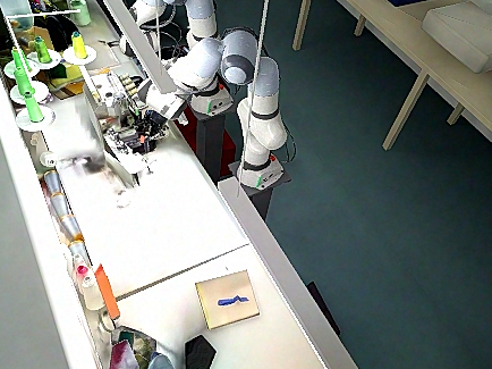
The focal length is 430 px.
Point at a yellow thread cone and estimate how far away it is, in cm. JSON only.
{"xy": [75, 36], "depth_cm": 189.6}
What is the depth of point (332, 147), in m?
3.285
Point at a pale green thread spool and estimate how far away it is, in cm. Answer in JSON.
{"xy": [79, 6], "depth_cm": 233.3}
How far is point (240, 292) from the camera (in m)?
1.574
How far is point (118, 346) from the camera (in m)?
1.280
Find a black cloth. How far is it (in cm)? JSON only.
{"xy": [201, 347], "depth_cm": 142.8}
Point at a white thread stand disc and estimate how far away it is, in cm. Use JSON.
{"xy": [67, 56], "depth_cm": 196.9}
